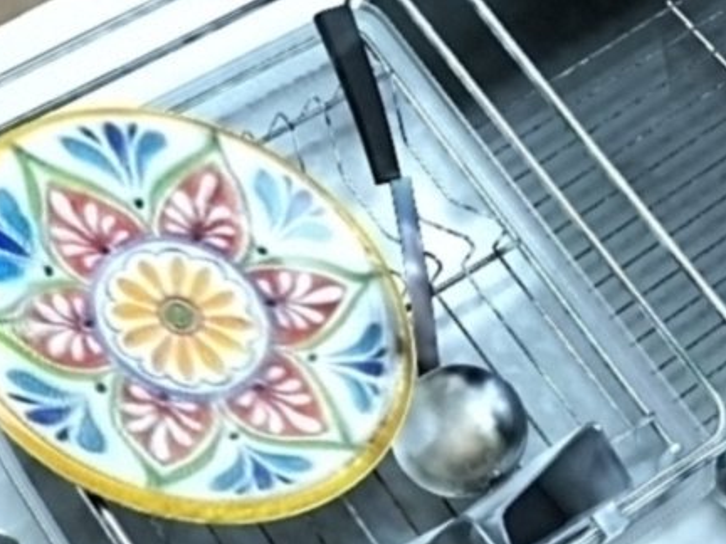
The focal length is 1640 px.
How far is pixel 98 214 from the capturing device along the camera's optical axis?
887 mm

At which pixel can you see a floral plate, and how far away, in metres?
(110, 267), 0.868 metres

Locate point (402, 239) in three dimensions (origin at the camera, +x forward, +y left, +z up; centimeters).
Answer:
(94.1, -2.2, 1.9)

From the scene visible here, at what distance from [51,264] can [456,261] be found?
26.7 cm

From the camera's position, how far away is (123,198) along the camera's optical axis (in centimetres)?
90.0

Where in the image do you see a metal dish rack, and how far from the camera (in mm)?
(673, 457), 937 mm

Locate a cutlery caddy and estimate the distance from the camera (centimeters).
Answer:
(511, 511), 88.4 centimeters

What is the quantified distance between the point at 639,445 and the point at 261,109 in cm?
31.3

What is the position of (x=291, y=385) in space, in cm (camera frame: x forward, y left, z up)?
(86.8, 3.8, -6.0)

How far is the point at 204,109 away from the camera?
102.9cm

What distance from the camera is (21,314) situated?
82.3 cm

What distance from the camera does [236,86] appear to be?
104.0cm

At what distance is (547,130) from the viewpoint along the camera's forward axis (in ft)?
4.383

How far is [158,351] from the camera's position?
2.778 ft

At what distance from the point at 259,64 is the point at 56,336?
26.2 centimetres

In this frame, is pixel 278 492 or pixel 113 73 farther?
pixel 113 73

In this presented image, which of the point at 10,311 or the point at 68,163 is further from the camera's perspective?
the point at 68,163

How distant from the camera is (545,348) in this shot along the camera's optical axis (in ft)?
3.243

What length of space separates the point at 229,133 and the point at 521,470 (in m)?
0.256
